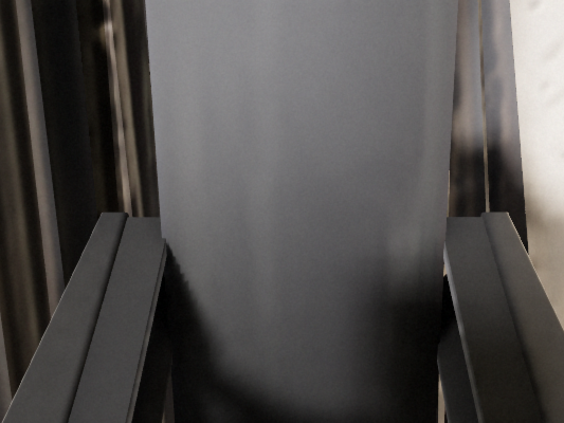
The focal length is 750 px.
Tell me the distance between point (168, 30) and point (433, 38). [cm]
4.1cm
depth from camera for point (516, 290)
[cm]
11.6cm
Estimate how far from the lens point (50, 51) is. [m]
0.150m
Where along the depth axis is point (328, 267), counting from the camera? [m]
0.129m
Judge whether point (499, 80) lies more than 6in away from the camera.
Yes
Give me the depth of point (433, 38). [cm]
11.7cm
